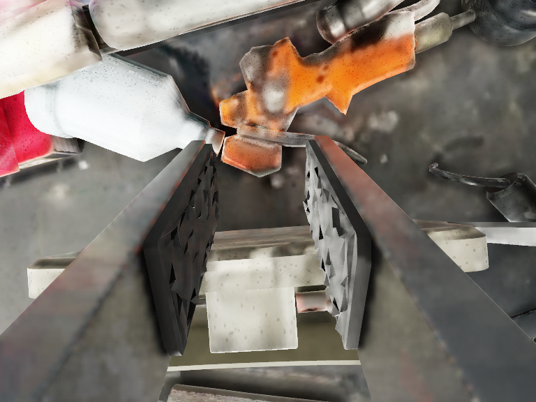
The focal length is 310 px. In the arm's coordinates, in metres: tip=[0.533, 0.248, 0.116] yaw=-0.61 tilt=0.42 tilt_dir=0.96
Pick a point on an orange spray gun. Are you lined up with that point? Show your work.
Orange spray gun: at (268, 70)
Going straight down, the gripper lands at: (264, 186)
Error right in the image ≈ 0.006 m
Error up in the image ≈ 0.070 m
Image right, in the arm's axes = (cos(yaw), sin(yaw)) = (cos(-0.61), sin(-0.61)) = (0.820, -0.573)
Image up, in the arm's axes = (-sin(yaw), cos(yaw)) = (0.573, 0.820)
Move = error right × image right + error up × image up = 0.006 × (0.820, -0.573) + 0.070 × (0.573, 0.820) = (0.045, 0.054) m
Goal = tip + move = (0.533, 0.248) + (0.045, 0.054) = (0.578, 0.302) m
Length of the move = √(0.045² + 0.054²) = 0.070 m
Lined up (within 0.02 m)? 0.070 ≥ 0.02, so no
